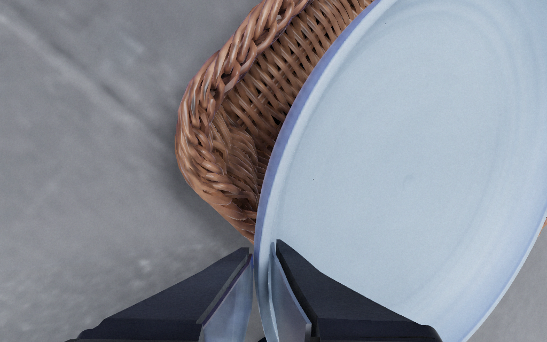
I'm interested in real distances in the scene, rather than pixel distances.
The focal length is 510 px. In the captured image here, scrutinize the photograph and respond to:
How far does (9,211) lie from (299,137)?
0.153 meters

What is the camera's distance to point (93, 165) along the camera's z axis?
245mm

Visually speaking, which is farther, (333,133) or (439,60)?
(439,60)

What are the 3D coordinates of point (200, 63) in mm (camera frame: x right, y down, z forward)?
(-37, -55, 259)

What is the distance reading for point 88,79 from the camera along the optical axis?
23.1 centimetres

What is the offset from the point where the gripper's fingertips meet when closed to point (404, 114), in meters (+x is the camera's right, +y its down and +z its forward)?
(0.060, -0.052, 0.033)

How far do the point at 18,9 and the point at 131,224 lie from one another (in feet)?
0.378

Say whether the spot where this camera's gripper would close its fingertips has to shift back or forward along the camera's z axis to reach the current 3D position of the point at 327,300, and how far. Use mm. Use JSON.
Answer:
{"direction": "back", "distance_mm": 61}

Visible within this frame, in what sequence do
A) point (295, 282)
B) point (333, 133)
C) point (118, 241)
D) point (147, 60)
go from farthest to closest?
point (118, 241) → point (147, 60) → point (333, 133) → point (295, 282)

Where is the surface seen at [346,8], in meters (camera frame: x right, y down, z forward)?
(0.040, -0.089, 0.277)

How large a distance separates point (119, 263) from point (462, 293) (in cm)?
18.8

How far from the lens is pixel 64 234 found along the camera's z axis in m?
0.248

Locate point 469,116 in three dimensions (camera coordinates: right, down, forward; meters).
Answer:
(0.095, -0.027, 0.245)

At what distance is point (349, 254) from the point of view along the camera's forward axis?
0.224 m

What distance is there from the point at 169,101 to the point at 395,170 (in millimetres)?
117

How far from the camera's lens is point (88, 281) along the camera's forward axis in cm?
26.3

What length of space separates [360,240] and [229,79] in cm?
9.2

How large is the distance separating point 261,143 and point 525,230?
6.07 inches

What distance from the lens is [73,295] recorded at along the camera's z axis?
0.261 meters

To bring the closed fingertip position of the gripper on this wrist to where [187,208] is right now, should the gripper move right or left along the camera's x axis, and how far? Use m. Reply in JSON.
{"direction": "left", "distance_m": 0.044}

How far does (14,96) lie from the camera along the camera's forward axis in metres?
0.217

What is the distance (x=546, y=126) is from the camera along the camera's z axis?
26.5 centimetres

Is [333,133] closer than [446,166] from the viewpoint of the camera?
Yes

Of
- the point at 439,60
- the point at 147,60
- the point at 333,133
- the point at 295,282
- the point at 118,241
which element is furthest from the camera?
the point at 118,241

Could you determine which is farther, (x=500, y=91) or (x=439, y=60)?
(x=500, y=91)

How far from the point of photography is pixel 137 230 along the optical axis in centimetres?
26.9

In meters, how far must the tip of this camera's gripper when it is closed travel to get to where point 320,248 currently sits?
0.038
